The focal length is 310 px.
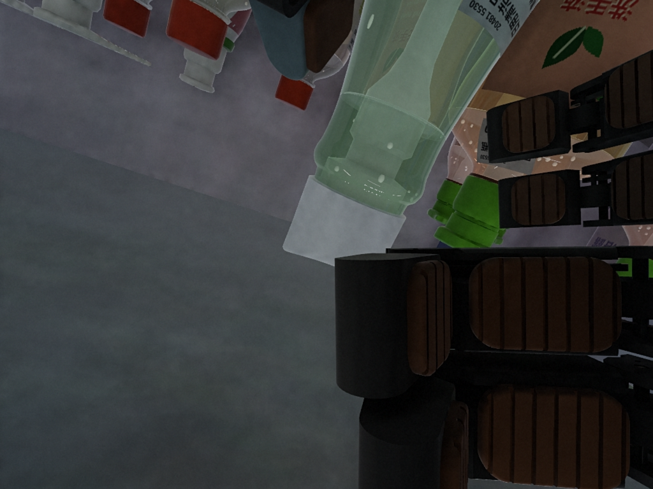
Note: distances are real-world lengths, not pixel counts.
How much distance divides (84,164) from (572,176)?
1.155 ft

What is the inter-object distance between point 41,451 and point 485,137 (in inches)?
7.74

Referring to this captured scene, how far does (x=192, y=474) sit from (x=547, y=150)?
150 millimetres

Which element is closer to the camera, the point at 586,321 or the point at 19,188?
the point at 586,321

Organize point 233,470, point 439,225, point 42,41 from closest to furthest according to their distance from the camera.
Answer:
point 233,470, point 42,41, point 439,225

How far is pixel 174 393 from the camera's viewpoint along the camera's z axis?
106 millimetres

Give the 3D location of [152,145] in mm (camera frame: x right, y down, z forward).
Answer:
(-180, -102, 323)

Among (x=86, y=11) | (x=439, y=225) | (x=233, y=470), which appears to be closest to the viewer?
(x=233, y=470)

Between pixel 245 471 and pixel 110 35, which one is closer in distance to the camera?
pixel 245 471

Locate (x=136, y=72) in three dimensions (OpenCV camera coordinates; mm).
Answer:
(-181, -164, 298)

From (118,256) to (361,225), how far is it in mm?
137

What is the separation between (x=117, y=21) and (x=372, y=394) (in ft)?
1.040

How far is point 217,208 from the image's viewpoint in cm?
31.5

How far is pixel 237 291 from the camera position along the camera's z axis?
7.17 inches

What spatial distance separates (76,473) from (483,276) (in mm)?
104

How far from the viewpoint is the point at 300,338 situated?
164 mm

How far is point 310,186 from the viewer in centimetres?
11.7

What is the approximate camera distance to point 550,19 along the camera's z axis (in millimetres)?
136

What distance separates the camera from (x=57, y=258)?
14.6cm

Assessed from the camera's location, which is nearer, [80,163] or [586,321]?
[586,321]

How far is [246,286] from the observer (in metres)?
0.192

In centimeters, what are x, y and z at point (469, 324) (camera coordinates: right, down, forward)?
(2.9, 1.6, 6.3)

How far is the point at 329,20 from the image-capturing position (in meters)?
0.073
